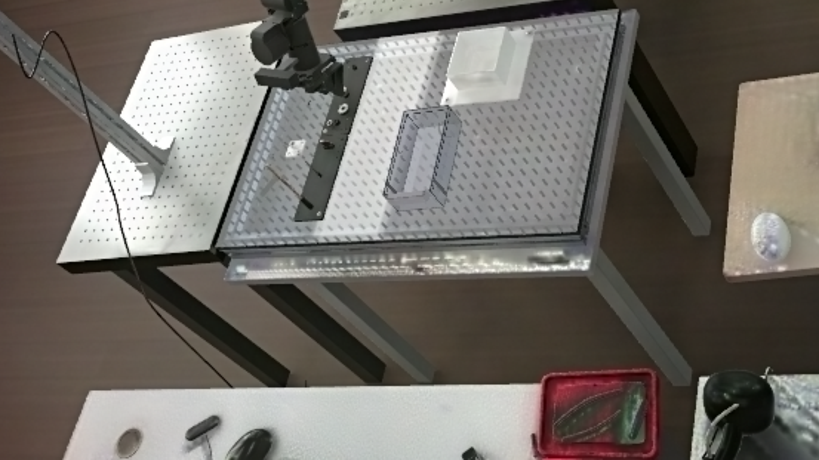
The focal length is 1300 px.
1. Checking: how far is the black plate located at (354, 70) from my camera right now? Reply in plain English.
Estimated at 2.74 metres.
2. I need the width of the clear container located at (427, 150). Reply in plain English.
Approximately 0.12 metres.
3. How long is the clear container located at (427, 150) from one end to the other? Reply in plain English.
It comes to about 0.21 metres.
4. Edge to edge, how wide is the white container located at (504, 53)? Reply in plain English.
Approximately 0.15 metres.
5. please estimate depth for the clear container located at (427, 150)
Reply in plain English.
The depth is 2.53 metres.
